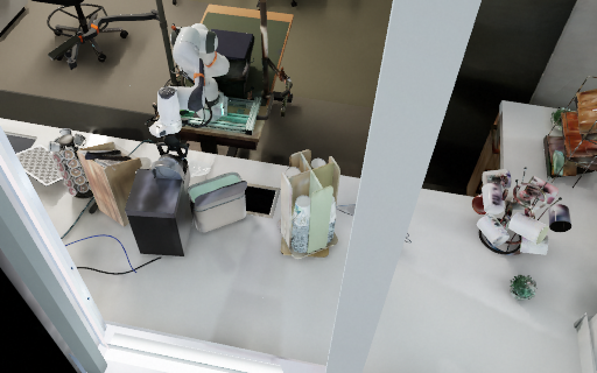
Q: So how far away from us is the container near (218, 209) in this picture? Answer in meters.
A: 2.48 m
Q: So how far away from us is the wooden cup dispenser near (300, 183) in this picture? Answer in meters.
A: 2.24 m
Q: So how far away from us is the snack rack near (562, 162) in this picture? Answer in meters.
A: 2.84 m
Q: So how far away from us is the wooden condiment organizer near (112, 195) in this picture? Answer in meters.
A: 2.40 m
Q: So how far away from us is the spot at (363, 147) in this picture? Answer in meters.
A: 4.15 m
